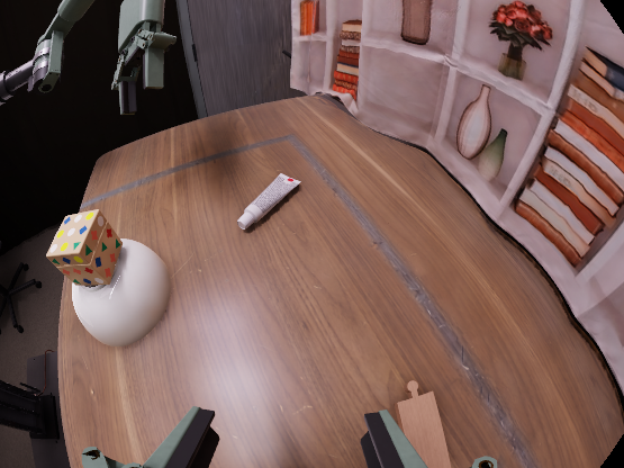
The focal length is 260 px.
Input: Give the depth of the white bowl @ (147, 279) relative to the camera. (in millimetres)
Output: 243 millimetres
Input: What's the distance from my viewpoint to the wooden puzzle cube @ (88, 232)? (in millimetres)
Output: 181 millimetres
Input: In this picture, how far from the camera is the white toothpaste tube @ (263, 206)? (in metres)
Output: 0.345 metres
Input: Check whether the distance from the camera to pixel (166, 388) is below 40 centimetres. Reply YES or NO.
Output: YES
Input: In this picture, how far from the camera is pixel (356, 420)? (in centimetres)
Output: 19.8 centimetres
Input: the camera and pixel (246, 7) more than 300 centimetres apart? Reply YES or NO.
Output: NO
